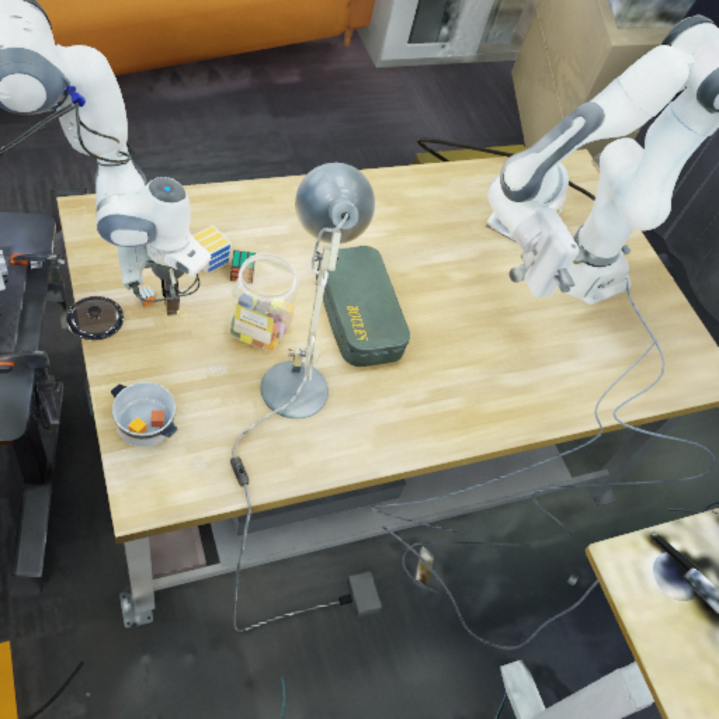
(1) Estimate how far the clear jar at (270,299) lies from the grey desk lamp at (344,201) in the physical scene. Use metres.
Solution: approx. 0.35 m
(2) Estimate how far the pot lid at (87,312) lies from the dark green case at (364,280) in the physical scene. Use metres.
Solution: approx. 0.63 m
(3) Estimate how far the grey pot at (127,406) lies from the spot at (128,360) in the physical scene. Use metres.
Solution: approx. 0.12 m
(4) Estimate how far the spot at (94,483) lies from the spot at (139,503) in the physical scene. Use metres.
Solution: approx. 0.86 m
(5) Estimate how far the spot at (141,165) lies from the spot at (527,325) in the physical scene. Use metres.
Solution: approx. 1.81 m
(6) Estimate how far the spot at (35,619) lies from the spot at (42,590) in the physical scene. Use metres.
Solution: approx. 0.08 m
